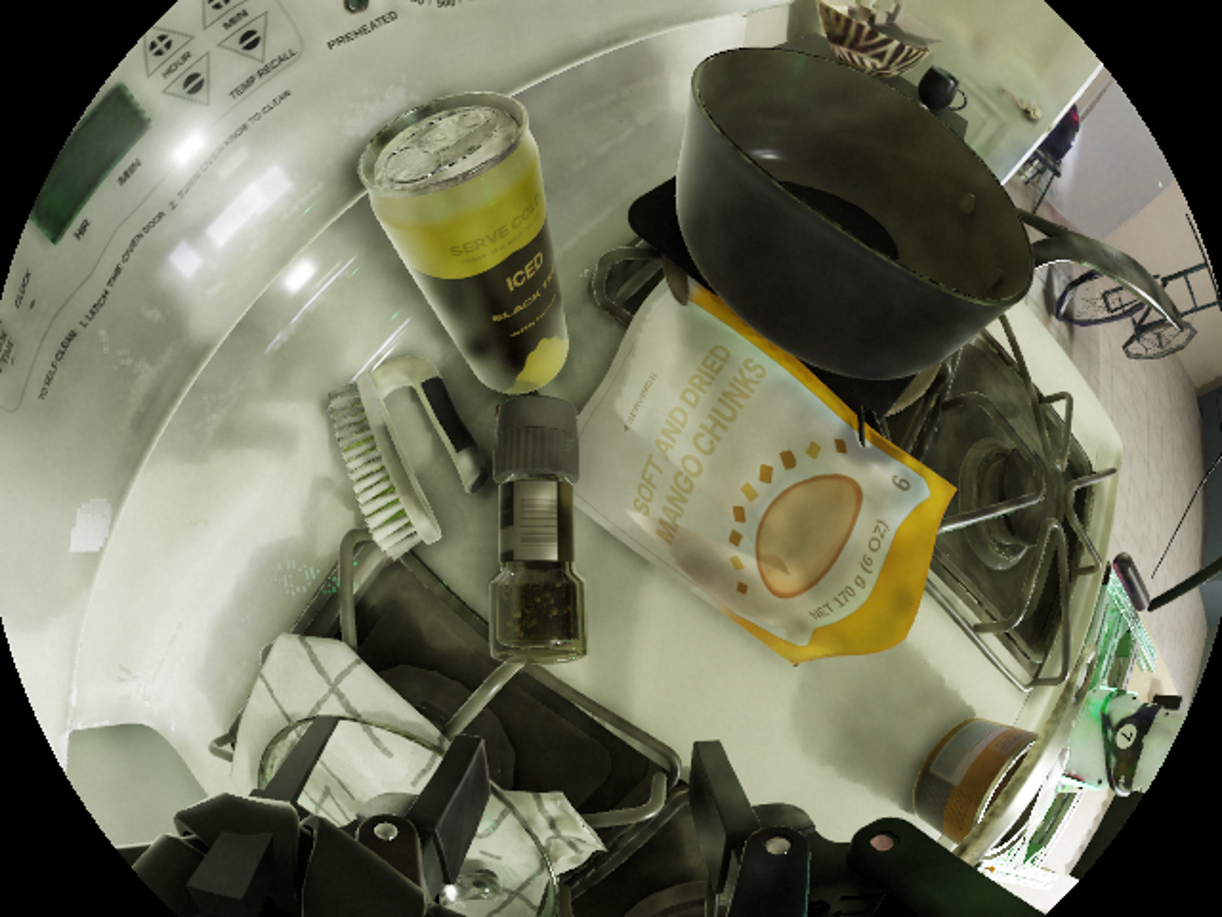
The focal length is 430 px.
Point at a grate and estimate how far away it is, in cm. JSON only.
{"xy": [1033, 568], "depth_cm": 17.3}
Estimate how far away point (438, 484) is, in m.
0.22
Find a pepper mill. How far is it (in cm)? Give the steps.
Position in the image: (533, 459)
Endpoints: (538, 395), (538, 664)
Size in pixels = 664 − 395 = 269 px
Physical size ≈ 11.5 cm
Distance = focal length × physical size / size in pixels = 430 × 11.5 / 269 = 18.4 cm
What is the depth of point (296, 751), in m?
0.04
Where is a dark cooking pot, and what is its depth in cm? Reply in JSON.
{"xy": [779, 287], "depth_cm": 13.7}
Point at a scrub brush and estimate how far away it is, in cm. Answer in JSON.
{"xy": [398, 526], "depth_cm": 18.4}
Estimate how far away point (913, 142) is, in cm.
15.4
